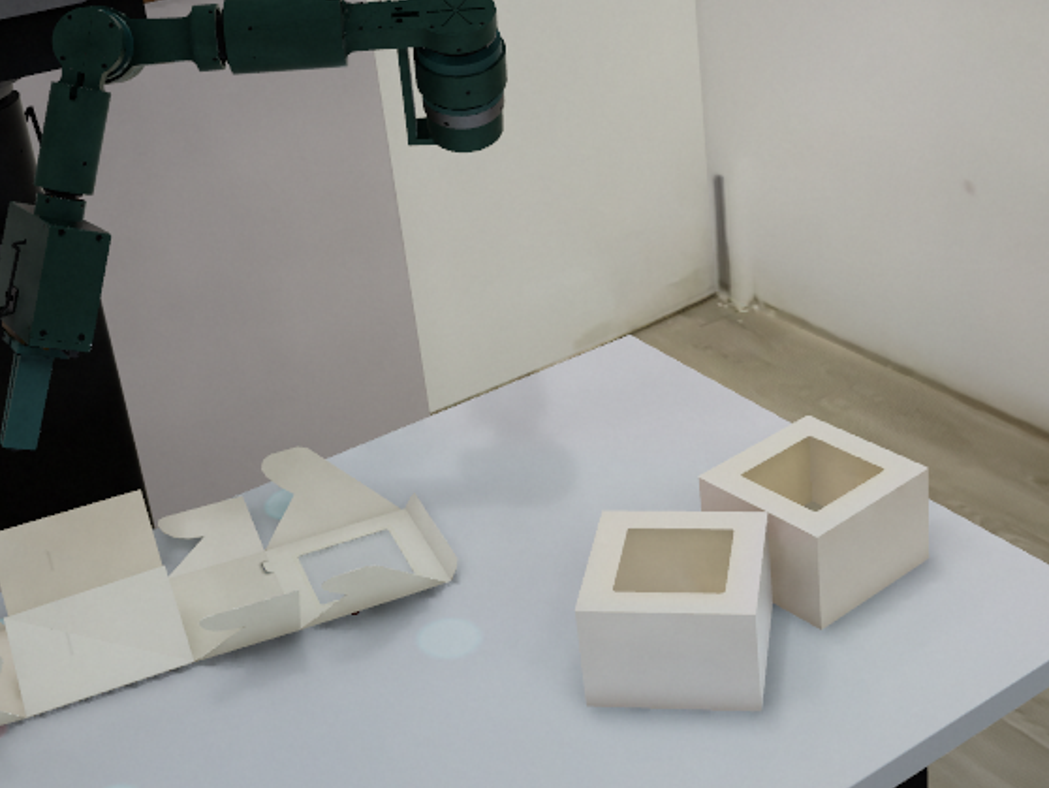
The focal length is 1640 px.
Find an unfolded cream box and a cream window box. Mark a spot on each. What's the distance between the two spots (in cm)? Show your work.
Unfolded cream box: pixel (363, 548), depth: about 132.6 cm
Cream window box: pixel (869, 506), depth: about 117.8 cm
Gap in the image plane: about 39.0 cm
Depth gap = 132.6 - 117.8 = 14.8 cm
Straight-line distance = sqrt(gap in the image plane^2 + depth gap^2) = sqrt(39.0^2 + 14.8^2) = 41.7 cm
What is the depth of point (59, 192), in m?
1.212
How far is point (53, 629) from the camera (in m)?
1.199
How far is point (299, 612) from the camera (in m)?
1.208
